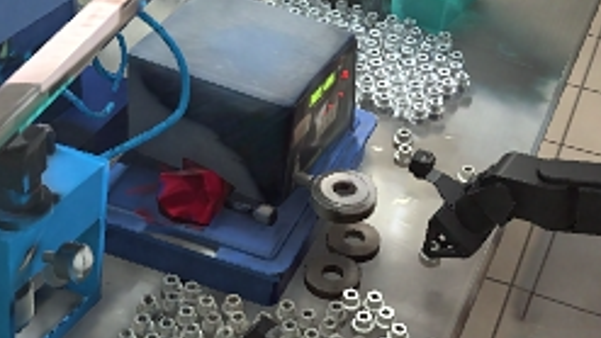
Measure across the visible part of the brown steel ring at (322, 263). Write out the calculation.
True size ≈ 7.2 cm
Edge pixels: (304, 277), (359, 277)
Size in the image = 359 − 304 = 55 px
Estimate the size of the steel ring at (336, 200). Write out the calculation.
True size ≈ 8.6 cm
Edge pixels: (311, 196), (377, 196)
Size in the image = 377 − 311 = 66 px
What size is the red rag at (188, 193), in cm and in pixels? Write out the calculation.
True size ≈ 8.9 cm
Edge pixels: (160, 174), (216, 213)
Size in the image = √((216 − 160)² + (213 − 174)²) = 68 px
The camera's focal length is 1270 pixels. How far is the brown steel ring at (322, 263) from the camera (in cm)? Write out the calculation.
Depth = focal length × true size ÷ size in the image = 1270 × 7.2 ÷ 55 = 166.3 cm
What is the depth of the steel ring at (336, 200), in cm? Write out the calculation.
Depth = focal length × true size ÷ size in the image = 1270 × 8.6 ÷ 66 = 165.5 cm
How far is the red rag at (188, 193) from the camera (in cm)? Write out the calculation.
Depth = focal length × true size ÷ size in the image = 1270 × 8.9 ÷ 68 = 166.2 cm
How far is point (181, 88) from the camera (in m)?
1.65
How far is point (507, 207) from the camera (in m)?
1.52
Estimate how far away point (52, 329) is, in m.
1.56
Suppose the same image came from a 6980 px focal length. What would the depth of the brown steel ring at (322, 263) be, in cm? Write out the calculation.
Depth = focal length × true size ÷ size in the image = 6980 × 7.2 ÷ 55 = 913.7 cm
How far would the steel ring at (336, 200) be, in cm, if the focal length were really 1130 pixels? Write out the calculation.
Depth = focal length × true size ÷ size in the image = 1130 × 8.6 ÷ 66 = 147.2 cm
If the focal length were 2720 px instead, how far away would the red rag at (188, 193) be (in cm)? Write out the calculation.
Depth = focal length × true size ÷ size in the image = 2720 × 8.9 ÷ 68 = 356.0 cm
